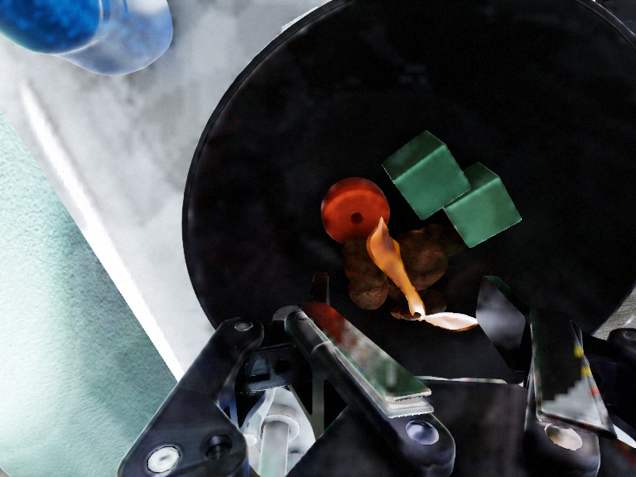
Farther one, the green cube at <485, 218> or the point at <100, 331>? The point at <100, 331>.
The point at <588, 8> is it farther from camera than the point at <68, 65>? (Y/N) N.
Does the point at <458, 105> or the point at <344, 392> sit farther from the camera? The point at <458, 105>.
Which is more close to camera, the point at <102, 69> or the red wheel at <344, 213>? The point at <102, 69>.
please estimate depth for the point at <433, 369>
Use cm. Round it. About 18 cm.
